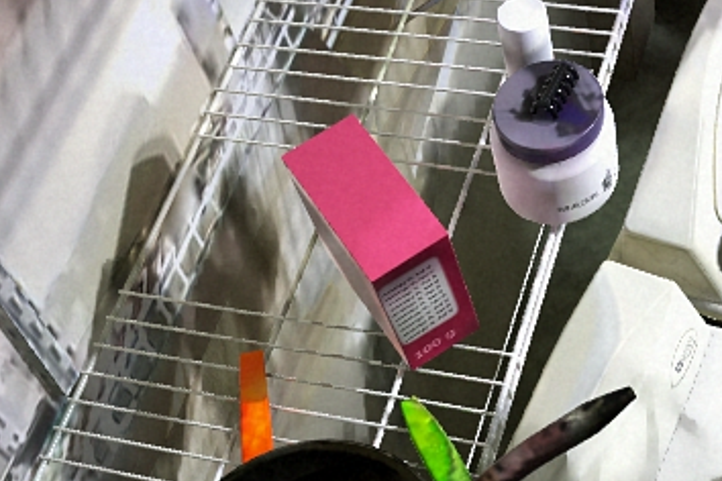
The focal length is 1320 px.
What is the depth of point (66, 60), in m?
1.005
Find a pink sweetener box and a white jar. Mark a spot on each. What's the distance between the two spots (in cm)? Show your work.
Pink sweetener box: at (353, 227), depth ≈ 93.5 cm
White jar: at (574, 182), depth ≈ 102.0 cm
Gap in the image plane ≈ 16.8 cm
Depth gap = 102.0 − 93.5 = 8.5 cm
Total distance = √(gap in the image plane² + depth gap²) = √(16.8² + 8.5²) = 18.8 cm
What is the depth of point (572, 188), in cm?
102.6
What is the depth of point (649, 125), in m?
2.622
